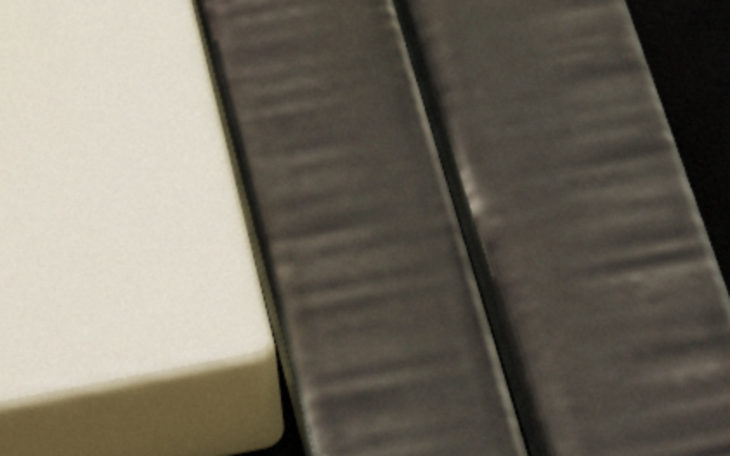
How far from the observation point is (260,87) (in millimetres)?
609

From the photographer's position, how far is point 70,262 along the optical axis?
58.0cm

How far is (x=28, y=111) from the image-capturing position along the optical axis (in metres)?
0.600

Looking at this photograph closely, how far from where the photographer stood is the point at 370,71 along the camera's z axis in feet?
2.000

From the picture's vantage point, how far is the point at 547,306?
578 mm

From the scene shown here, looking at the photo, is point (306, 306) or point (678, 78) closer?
point (306, 306)

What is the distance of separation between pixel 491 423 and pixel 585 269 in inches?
1.15

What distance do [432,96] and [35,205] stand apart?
0.060 m

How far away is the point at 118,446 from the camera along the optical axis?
0.575 meters

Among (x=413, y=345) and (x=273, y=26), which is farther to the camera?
(x=273, y=26)

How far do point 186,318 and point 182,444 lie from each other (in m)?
0.018

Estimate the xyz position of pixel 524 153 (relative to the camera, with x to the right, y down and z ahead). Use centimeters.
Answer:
(2.2, -1.0, 59.7)

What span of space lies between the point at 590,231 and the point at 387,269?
0.028 m

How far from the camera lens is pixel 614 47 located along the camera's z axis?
2.002ft

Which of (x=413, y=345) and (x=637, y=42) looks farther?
(x=637, y=42)

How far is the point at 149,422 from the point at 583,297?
5.9cm

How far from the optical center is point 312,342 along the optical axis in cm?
57.6

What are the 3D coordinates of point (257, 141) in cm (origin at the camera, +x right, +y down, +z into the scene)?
(-1.5, -1.2, 60.2)

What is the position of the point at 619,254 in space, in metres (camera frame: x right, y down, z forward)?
(0.034, 0.003, 0.584)

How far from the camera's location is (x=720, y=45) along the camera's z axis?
2.065ft

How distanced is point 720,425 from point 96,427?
81 millimetres
